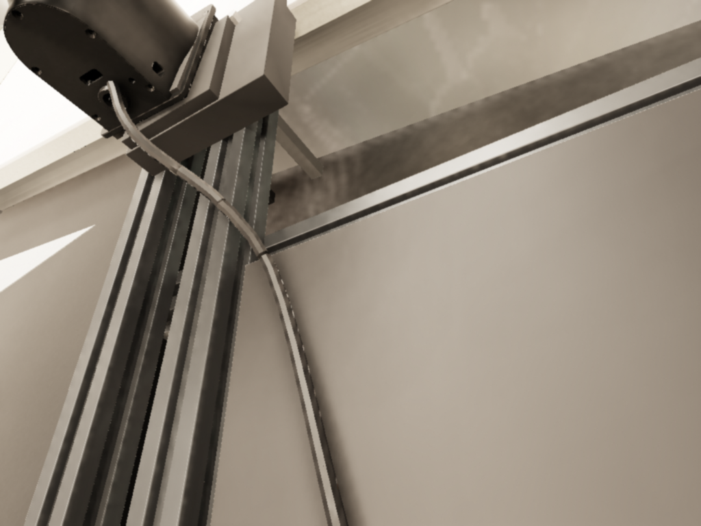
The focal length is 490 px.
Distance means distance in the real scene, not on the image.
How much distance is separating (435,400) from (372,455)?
2.9 centimetres

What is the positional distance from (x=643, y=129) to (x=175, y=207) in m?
0.286

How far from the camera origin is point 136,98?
0.303m

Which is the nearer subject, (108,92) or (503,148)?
(503,148)

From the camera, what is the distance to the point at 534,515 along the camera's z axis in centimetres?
13.6

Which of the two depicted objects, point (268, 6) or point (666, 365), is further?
point (268, 6)

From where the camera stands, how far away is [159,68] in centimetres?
30.2

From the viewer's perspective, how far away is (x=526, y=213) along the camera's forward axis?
0.187 meters

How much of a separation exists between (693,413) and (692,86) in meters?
0.145

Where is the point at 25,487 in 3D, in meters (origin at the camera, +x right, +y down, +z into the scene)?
(-0.218, 0.151, 0.331)

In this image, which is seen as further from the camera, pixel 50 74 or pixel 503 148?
pixel 50 74

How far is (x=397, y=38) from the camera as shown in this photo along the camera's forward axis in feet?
3.882

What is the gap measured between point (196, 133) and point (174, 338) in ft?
0.469

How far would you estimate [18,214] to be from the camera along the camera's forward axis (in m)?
0.626

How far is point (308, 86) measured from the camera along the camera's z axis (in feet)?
4.361

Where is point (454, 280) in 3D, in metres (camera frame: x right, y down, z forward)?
(0.040, 0.007, 0.189)

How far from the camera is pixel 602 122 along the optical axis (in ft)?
0.717
